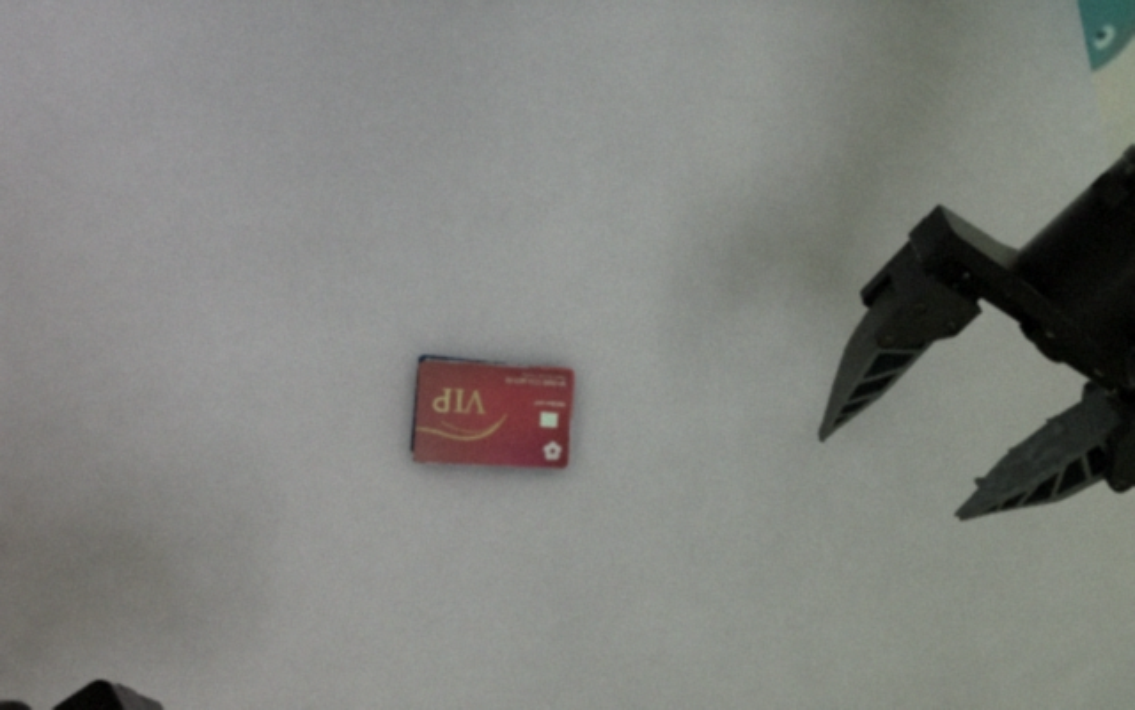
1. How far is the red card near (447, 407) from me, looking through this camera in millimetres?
481 millimetres
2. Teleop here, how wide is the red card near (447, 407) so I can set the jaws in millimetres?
54 millimetres
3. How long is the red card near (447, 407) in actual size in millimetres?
85 millimetres
